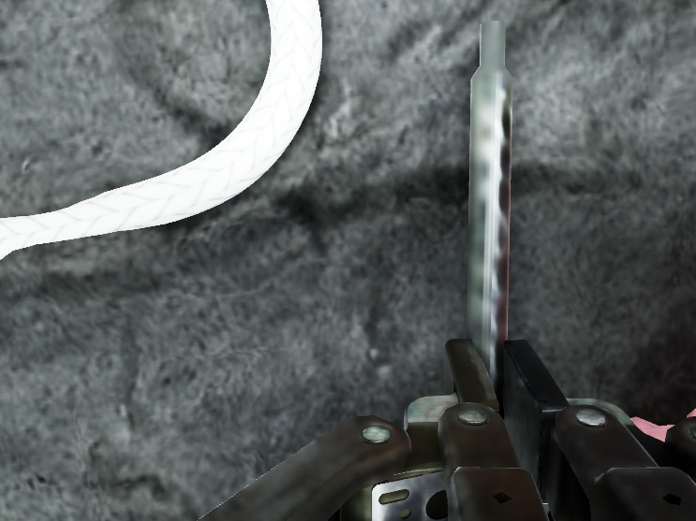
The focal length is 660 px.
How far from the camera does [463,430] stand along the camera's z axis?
0.383ft

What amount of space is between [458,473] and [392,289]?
0.09 meters

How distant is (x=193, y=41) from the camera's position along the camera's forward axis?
184 millimetres

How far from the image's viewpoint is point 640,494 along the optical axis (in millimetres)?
92

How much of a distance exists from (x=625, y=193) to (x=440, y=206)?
0.171ft

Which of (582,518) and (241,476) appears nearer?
(582,518)

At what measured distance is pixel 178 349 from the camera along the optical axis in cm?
18.9

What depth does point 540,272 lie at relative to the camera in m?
0.19

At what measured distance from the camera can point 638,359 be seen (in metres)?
0.19

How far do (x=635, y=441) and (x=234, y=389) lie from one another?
114 millimetres

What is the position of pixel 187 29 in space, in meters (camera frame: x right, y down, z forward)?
(-0.044, -0.064, 0.183)

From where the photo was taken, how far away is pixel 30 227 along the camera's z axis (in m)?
0.18

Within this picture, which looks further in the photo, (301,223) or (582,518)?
(301,223)

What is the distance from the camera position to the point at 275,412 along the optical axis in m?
0.19

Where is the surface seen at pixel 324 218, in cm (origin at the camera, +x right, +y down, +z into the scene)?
(-0.6, -1.2, 18.2)

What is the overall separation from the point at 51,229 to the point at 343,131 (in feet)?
0.27
